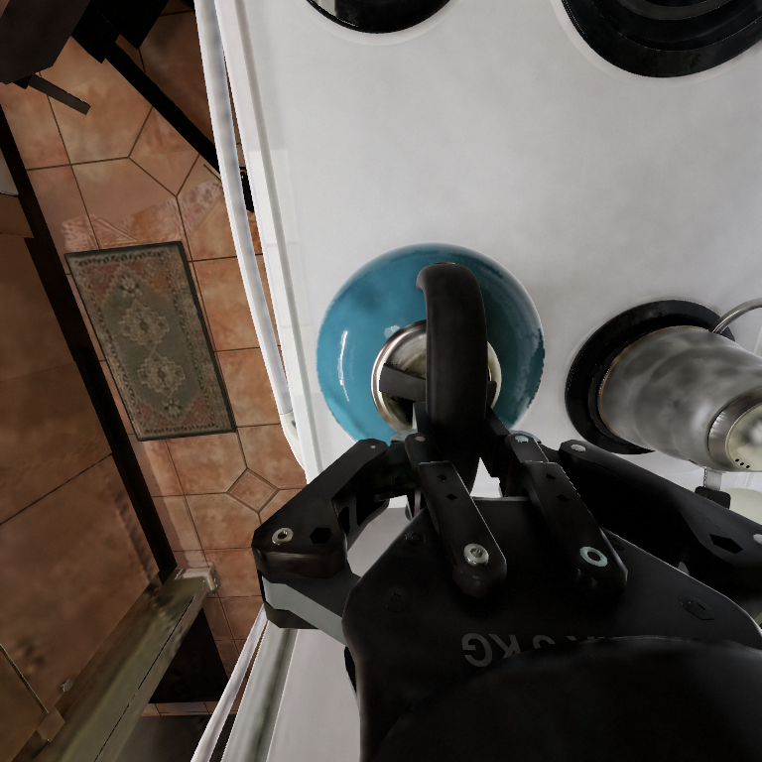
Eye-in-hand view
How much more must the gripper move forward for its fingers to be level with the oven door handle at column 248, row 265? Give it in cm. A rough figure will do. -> 26 centimetres
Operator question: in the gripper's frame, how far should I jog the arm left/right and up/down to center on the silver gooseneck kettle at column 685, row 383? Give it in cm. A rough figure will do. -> right: 23 centimetres and down: 2 centimetres
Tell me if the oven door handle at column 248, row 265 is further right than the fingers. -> no
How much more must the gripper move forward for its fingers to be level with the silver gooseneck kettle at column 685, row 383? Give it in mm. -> 114 millimetres
